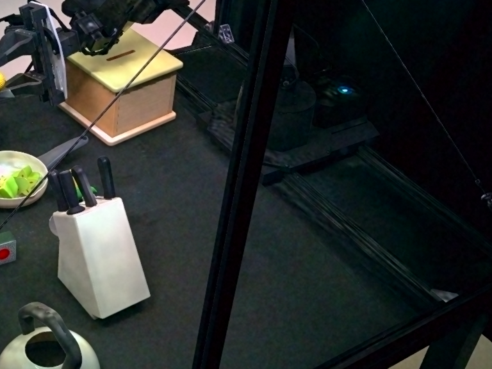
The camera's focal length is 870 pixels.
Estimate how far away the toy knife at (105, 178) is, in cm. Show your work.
True span ≈ 5.5 cm
Edges: (105, 199), (107, 157)
Apparent span = sqrt((107 - 105)^2 + (199 - 157)^2) = 42 px
Distance from the camera = focal length * true span / apparent span = 870 * 5.5 / 42 = 113.9 cm
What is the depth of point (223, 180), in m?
1.38
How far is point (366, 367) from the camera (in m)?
1.11
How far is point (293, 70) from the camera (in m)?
1.33
